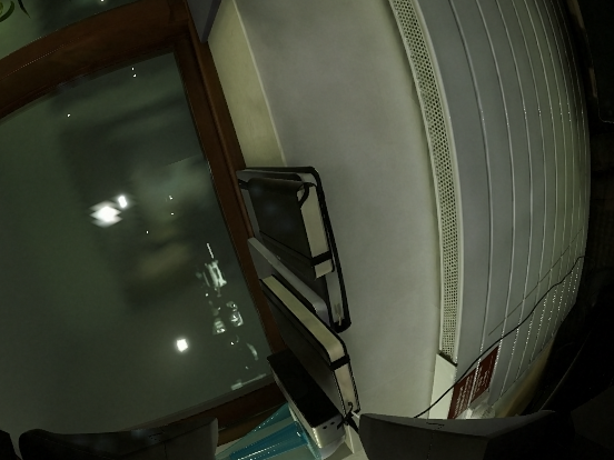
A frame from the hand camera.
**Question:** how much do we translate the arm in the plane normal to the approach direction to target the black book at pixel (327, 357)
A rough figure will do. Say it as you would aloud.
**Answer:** Right by three centimetres, up by zero centimetres.

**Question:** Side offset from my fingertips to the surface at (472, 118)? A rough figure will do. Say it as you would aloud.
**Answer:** Right by twenty-three centimetres.

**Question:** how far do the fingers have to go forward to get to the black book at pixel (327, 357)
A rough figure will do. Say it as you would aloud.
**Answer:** Nine centimetres.

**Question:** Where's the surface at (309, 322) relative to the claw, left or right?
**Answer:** Right.

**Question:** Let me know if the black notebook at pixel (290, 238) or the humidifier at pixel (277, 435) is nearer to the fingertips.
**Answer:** The black notebook.

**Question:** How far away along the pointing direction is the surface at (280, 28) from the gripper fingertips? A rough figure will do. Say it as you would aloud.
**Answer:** Eleven centimetres.

